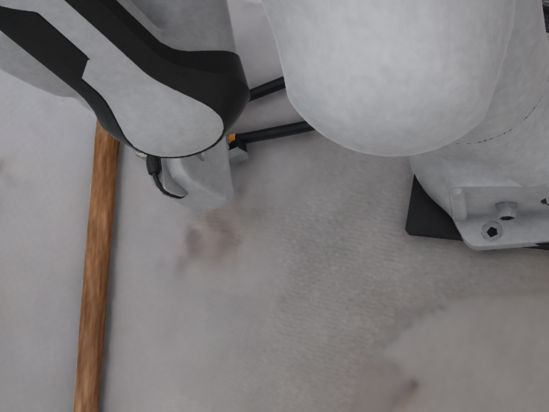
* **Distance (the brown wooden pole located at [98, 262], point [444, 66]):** 53 cm
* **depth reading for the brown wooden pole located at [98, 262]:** 83 cm
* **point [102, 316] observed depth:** 81 cm
